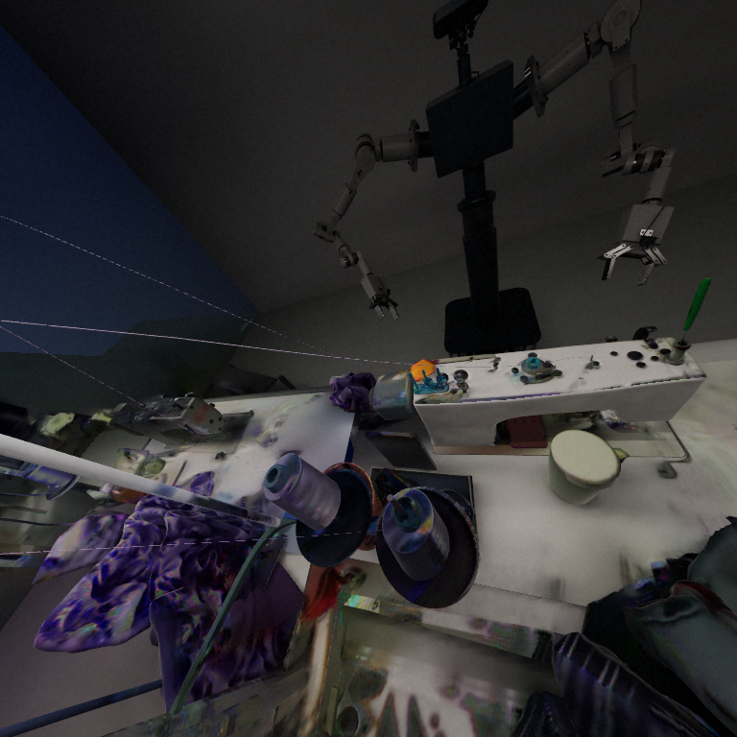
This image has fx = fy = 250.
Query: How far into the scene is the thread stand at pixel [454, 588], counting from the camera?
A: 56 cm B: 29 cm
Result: B
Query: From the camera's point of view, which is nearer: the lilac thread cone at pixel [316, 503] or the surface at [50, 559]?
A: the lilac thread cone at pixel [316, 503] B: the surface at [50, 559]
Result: A
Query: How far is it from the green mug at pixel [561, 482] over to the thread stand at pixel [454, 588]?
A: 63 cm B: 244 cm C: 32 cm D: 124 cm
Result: C
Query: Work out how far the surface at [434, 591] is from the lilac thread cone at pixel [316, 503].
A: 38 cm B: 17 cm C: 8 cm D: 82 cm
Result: B
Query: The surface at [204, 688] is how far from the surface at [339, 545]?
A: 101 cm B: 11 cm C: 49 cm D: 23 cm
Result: C
